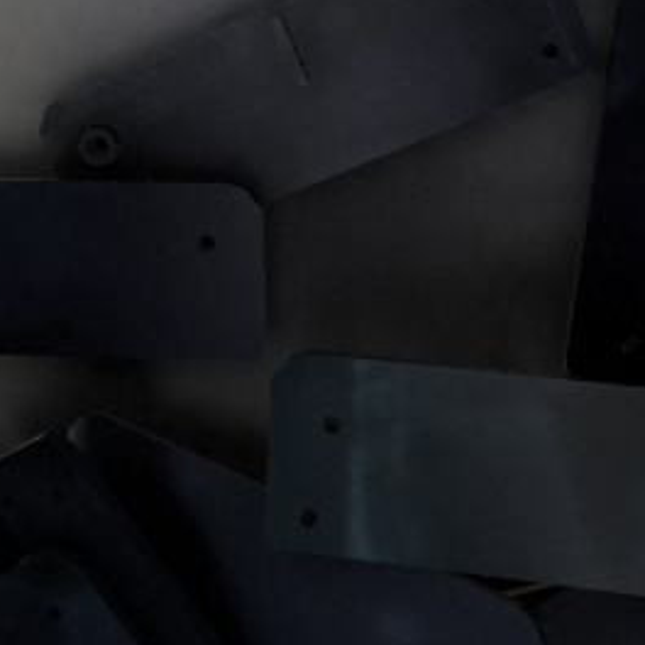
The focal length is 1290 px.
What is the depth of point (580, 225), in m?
0.201
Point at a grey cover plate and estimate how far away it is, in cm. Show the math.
Position in the image: (580, 482)
Edges: (564, 585), (591, 376)
Size in pixels = sqrt((591 - 564)**2 + (585 - 376)**2) = 211 px
True size ~ 2.9 cm
Depth = focal length * true size / size in pixels = 1290 * 2.9 / 211 = 17.7 cm
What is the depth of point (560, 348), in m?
0.204
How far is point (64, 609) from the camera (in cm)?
18.7
